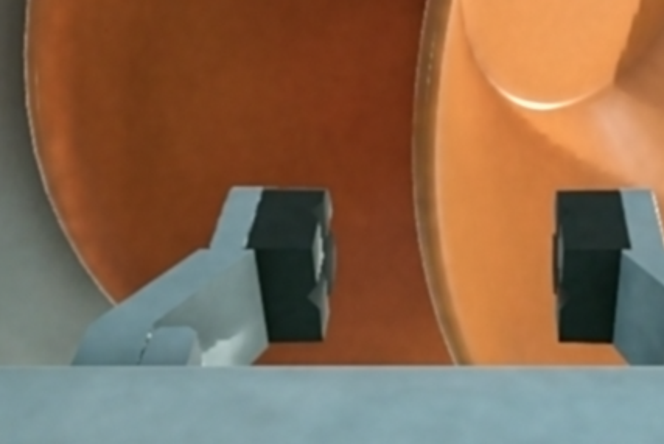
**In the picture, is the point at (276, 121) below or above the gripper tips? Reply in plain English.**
In the picture, the point at (276, 121) is above the gripper tips.

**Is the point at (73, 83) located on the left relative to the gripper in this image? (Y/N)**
Y

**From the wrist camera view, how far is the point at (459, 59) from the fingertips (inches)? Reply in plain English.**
About 2.5 in straight-line.

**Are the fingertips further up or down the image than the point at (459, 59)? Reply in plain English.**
In the image, the fingertips appear further down.

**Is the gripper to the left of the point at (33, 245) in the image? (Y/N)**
N

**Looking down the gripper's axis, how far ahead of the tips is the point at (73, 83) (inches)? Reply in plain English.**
0.5 in.

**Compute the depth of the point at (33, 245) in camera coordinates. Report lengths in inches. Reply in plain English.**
Around 7.6 in.

